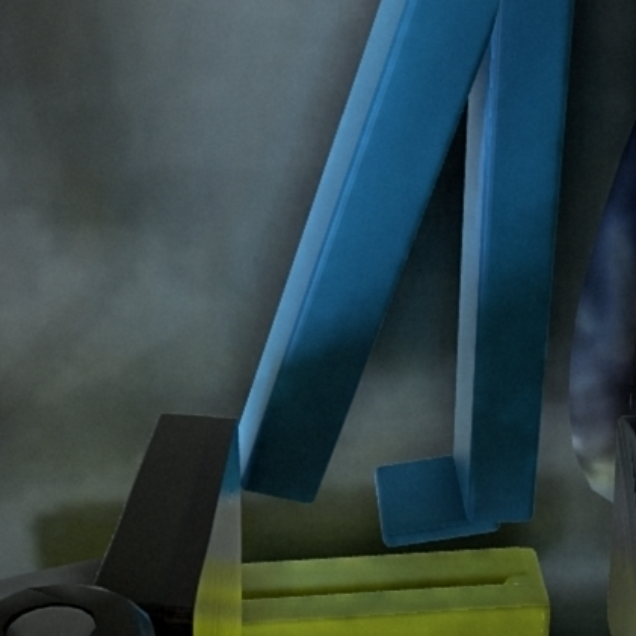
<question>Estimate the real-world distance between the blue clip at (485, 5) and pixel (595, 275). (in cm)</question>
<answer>About 4.0 centimetres, straight-line.</answer>
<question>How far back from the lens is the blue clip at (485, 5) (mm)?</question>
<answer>Around 102 millimetres.</answer>
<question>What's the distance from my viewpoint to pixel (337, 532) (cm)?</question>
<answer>About 14.9 centimetres.</answer>
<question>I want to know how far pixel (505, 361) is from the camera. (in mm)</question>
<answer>About 118 millimetres.</answer>
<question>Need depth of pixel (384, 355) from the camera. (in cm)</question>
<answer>Approximately 13.8 centimetres.</answer>
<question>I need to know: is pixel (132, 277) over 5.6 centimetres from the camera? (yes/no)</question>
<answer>yes</answer>
